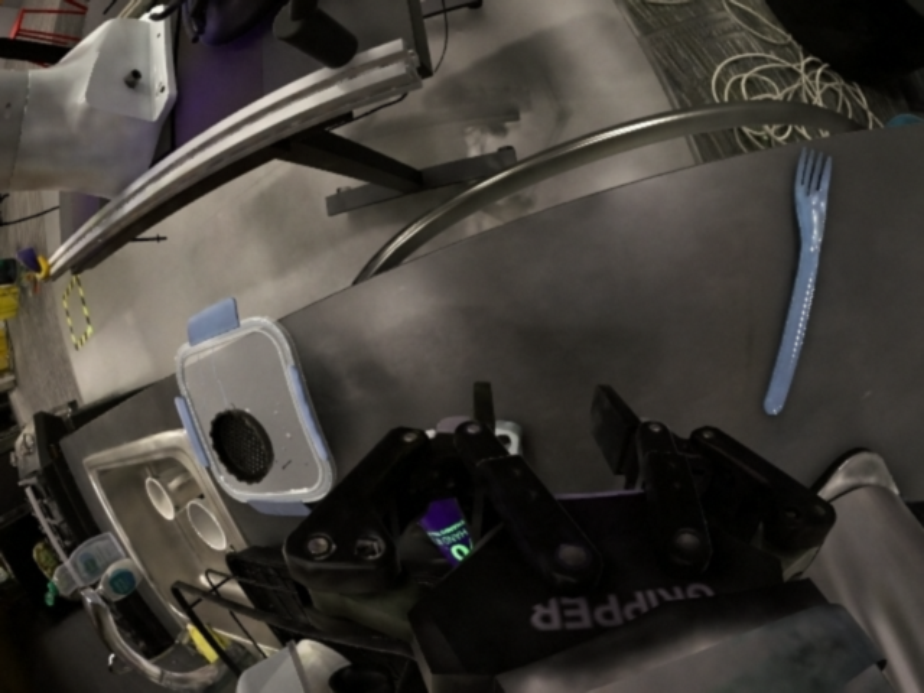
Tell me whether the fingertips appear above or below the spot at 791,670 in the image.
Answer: Above.
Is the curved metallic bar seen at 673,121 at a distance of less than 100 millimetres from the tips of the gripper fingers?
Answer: No.
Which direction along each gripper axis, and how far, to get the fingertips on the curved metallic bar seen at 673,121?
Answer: Right by 136 millimetres, up by 166 millimetres and forward by 150 millimetres.
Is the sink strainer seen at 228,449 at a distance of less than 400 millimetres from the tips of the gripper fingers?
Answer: Yes.
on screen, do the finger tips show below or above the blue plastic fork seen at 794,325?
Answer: Below.
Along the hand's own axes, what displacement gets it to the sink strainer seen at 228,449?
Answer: Left by 260 millimetres, down by 125 millimetres and forward by 135 millimetres.
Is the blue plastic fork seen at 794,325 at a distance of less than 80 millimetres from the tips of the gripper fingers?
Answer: No.
